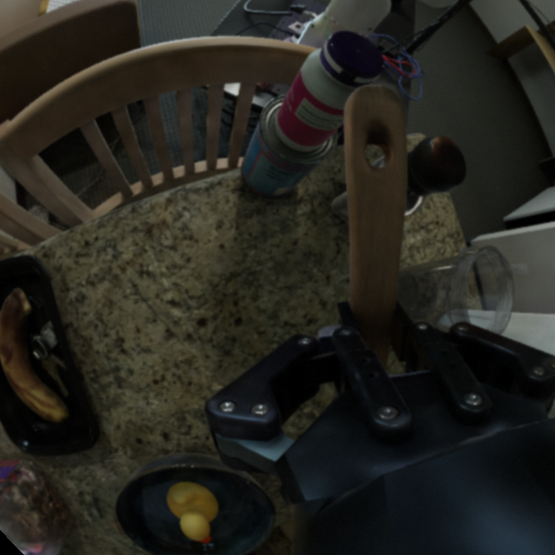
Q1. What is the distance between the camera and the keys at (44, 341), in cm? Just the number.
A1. 25.7

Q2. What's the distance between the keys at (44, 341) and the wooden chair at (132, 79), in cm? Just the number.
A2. 31.7

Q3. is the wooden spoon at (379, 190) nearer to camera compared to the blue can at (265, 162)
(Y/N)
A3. Y

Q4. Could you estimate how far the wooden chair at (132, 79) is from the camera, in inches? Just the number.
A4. 9.6

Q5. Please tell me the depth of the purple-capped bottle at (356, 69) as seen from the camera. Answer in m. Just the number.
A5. 0.127

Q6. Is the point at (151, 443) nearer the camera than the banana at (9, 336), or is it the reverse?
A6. banana at (9, 336)

